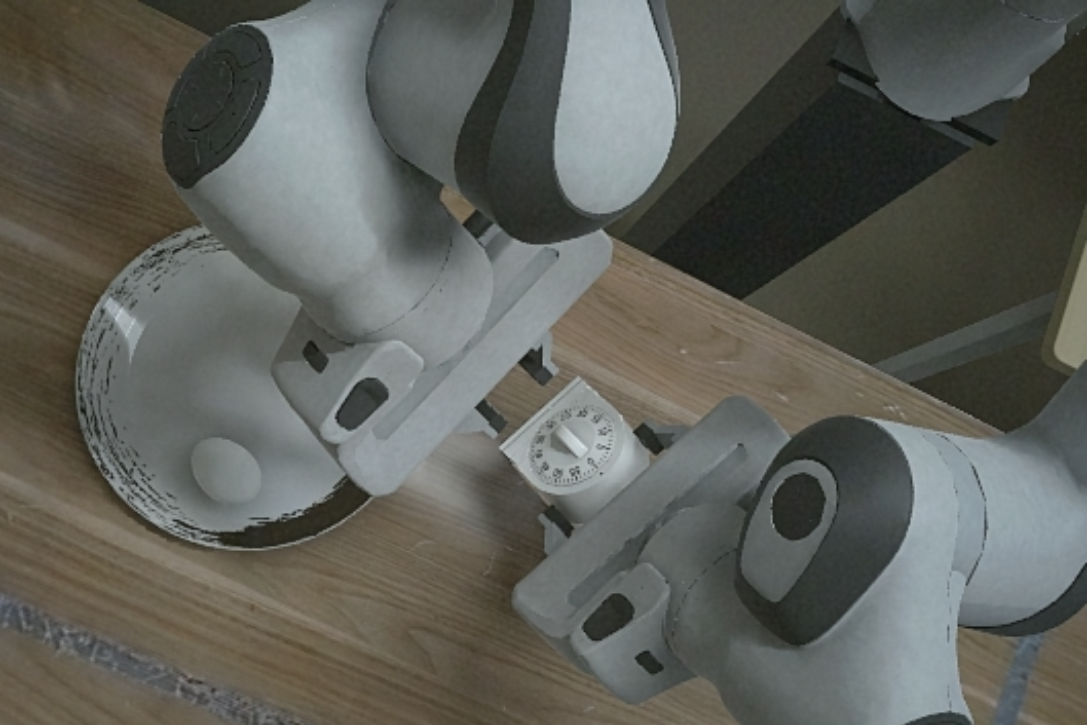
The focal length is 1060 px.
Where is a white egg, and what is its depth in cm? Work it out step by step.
Pixel: (237, 475)
Edges: (198, 443), (253, 498)
Span in pixels = √((253 − 198)² + (498 − 443)²) = 78 px
Real span ≈ 5.8 cm
Distance = focal length × real span / span in pixels = 1060 × 5.8 / 78 = 78.8 cm
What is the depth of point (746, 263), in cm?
134.4
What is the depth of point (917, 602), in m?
0.472
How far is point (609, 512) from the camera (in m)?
0.675
